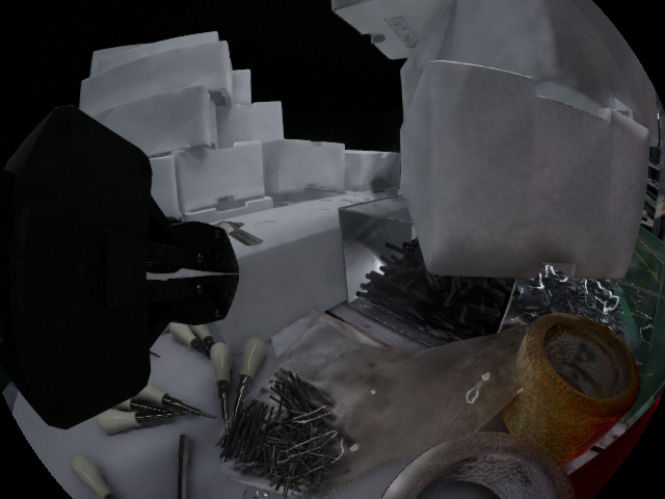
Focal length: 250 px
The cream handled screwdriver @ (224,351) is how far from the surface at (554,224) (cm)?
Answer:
~27.5 cm
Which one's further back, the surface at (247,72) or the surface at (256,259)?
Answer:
the surface at (247,72)
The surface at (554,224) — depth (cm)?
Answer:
~9.2 cm
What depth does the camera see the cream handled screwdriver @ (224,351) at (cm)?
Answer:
~21.2 cm
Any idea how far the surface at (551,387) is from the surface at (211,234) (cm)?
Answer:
~20.2 cm
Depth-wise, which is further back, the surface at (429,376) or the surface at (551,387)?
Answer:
the surface at (429,376)
